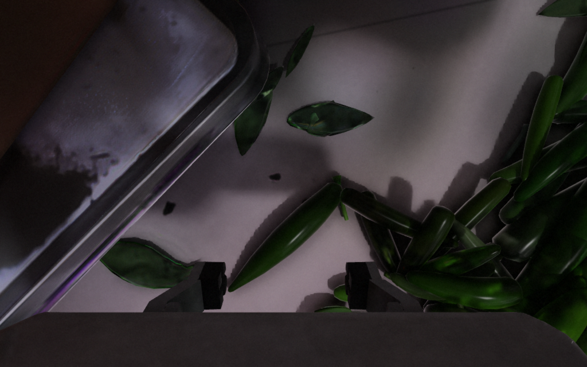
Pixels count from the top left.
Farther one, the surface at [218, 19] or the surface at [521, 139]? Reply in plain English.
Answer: The surface at [521, 139], it's more distant.
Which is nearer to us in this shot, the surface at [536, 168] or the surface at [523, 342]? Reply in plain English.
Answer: I'd say the surface at [523, 342].
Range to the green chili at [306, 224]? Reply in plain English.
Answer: Somewhere near 25.3 cm.
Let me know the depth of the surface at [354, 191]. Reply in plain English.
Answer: 25.0 cm.
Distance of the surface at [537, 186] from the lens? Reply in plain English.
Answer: I'd estimate 24.1 cm.
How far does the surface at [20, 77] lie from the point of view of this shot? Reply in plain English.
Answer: 18.0 cm from the camera.
